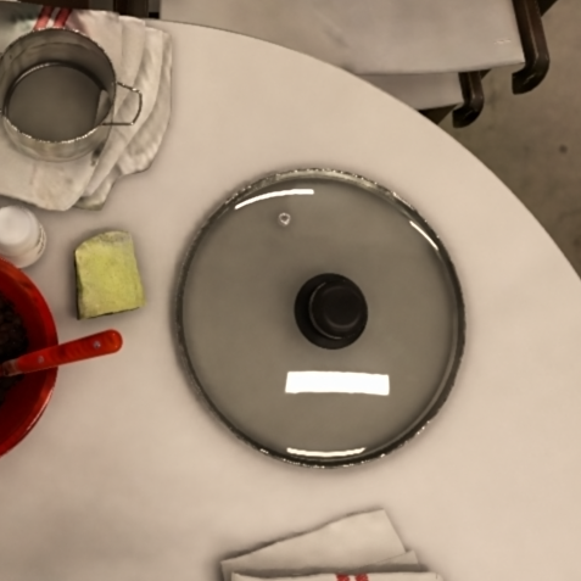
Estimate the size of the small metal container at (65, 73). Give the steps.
Physical span ≈ 10.4 cm
Edge pixels: (16, 39), (98, 144)
Span in pixels = √((98 − 16)² + (144 − 39)²) = 133 px
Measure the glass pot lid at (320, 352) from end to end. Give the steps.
Physical span ≈ 24.4 cm
Edge pixels: (320, 168), (320, 468)
Span in pixels = 468 − 168 = 300 px
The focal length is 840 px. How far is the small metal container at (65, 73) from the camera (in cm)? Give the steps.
Distance = focal length × physical span / span in pixels = 840 × 10.4 / 133 = 65.7 cm
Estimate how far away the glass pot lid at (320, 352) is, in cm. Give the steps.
Distance = focal length × physical span / span in pixels = 840 × 24.4 / 300 = 68.3 cm
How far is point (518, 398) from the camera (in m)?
0.706
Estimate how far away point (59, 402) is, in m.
0.658
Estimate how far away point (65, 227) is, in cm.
68.9
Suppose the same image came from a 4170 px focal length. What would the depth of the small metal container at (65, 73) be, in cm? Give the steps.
Distance = focal length × physical span / span in pixels = 4170 × 10.4 / 133 = 326.1 cm
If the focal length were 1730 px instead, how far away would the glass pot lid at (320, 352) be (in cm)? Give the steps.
Distance = focal length × physical span / span in pixels = 1730 × 24.4 / 300 = 140.7 cm
